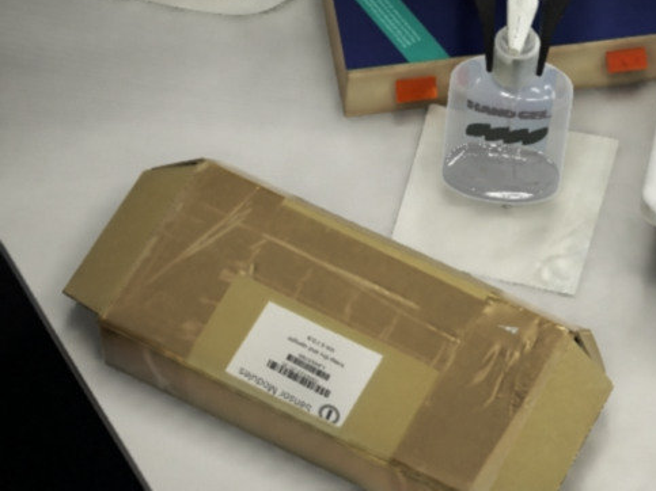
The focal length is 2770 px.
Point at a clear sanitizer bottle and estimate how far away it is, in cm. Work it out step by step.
Pixel: (529, 152)
Edges: (445, 124), (566, 137)
Size in the image = √((566 - 445)² + (137 - 124)²) = 122 px
Physical size ≈ 7.2 cm
Depth = focal length × physical size / size in the image = 2770 × 7.2 / 122 = 163.5 cm
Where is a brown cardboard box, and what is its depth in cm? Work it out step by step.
Pixel: (224, 292)
Edges: (99, 235), (577, 454)
Size in the image = √((577 - 99)² + (454 - 235)²) = 526 px
Physical size ≈ 31.4 cm
Depth = focal length × physical size / size in the image = 2770 × 31.4 / 526 = 165.4 cm
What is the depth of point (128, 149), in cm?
173.8
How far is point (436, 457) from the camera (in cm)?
155.2
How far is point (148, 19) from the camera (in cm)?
180.1
